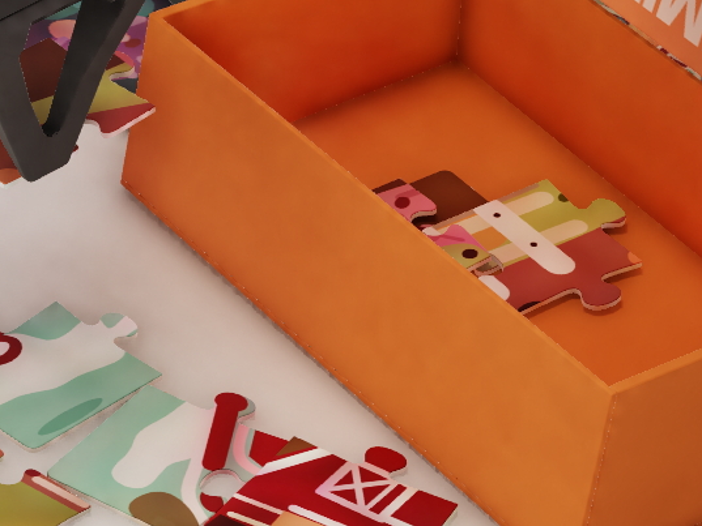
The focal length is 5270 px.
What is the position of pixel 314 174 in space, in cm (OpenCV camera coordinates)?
(-1.0, -2.5, 147.3)

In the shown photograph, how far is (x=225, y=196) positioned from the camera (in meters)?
1.51

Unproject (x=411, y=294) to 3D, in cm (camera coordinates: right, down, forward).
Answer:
(1.7, 0.9, 144.8)

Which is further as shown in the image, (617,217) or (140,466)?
(617,217)

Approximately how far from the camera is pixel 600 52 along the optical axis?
154.5 cm

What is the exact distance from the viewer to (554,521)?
4.652 feet

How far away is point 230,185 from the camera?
4.947 ft

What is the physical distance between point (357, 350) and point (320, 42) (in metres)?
0.13

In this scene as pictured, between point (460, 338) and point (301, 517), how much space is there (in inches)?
2.57

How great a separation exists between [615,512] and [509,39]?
0.713 ft

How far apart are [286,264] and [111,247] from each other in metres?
0.07

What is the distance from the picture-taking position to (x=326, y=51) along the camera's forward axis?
157.3cm

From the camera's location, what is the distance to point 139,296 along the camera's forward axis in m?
1.51

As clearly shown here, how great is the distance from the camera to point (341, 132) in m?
1.58

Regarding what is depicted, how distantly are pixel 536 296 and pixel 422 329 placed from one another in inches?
2.88

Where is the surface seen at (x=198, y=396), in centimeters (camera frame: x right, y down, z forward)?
(-4.3, 3.7, 147.9)

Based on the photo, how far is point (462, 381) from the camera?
1438mm

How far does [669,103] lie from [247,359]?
0.14 metres

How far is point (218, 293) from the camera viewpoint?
4.979 feet
